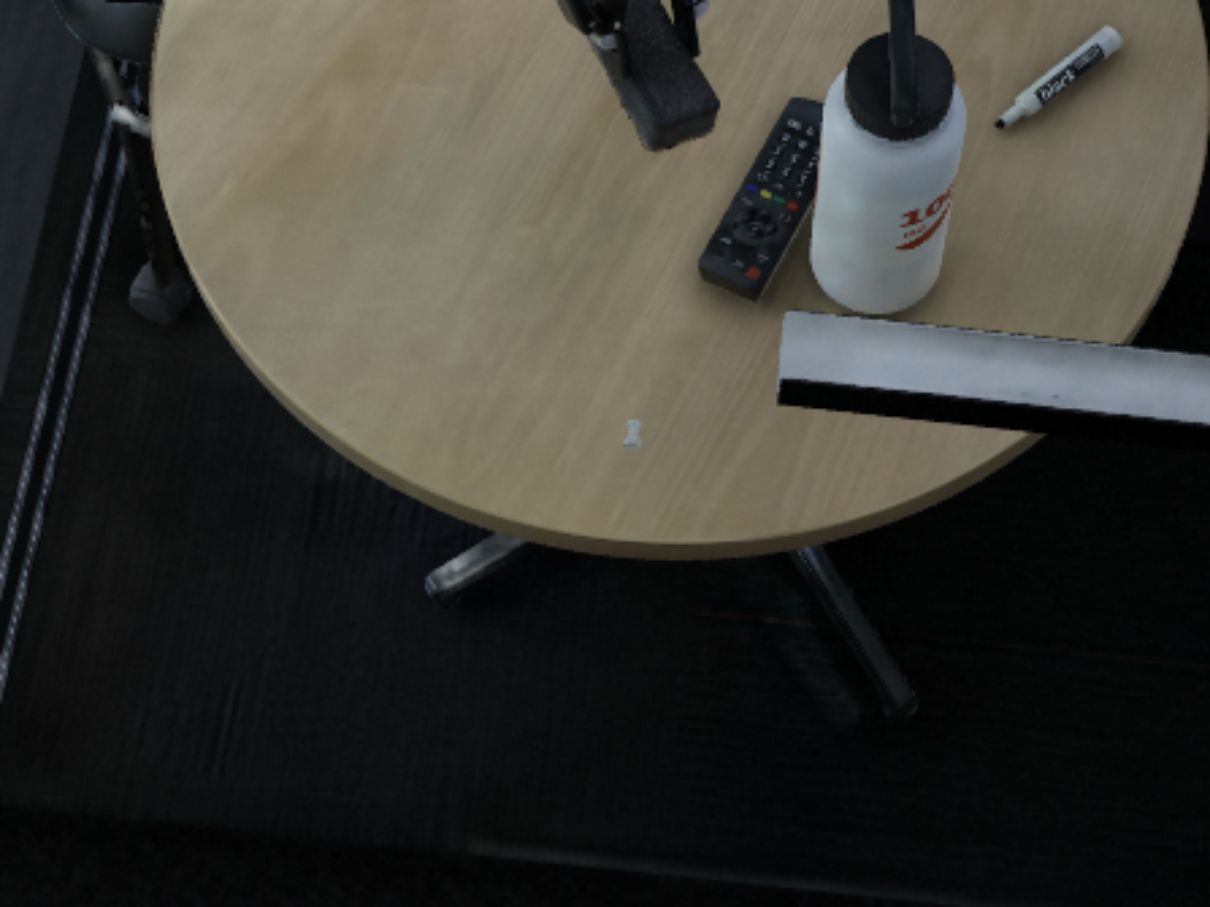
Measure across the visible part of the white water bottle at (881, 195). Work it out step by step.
Physical span ≈ 8.7 cm
Edge pixels: (817, 184), (949, 207)
Span in the image = √((949 − 817)² + (207 − 184)²) = 134 px
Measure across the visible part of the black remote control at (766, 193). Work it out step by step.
Physical span ≈ 5.0 cm
Edge pixels: (744, 181), (806, 215)
Span in the image = √((806 − 744)² + (215 − 181)²) = 71 px
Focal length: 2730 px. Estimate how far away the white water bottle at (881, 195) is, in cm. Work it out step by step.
Depth = focal length × physical span / span in the image = 2730 × 8.7 / 134 = 177.2 cm
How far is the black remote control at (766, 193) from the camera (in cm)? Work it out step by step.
Depth = focal length × physical span / span in the image = 2730 × 5.0 / 71 = 192.3 cm
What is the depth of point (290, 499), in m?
2.556
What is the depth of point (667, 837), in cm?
239.5
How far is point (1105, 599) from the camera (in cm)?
249.3
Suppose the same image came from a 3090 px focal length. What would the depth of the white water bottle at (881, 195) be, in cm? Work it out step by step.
Depth = focal length × physical span / span in the image = 3090 × 8.7 / 134 = 200.6 cm
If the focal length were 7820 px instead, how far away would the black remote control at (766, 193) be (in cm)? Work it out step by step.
Depth = focal length × physical span / span in the image = 7820 × 5.0 / 71 = 550.7 cm
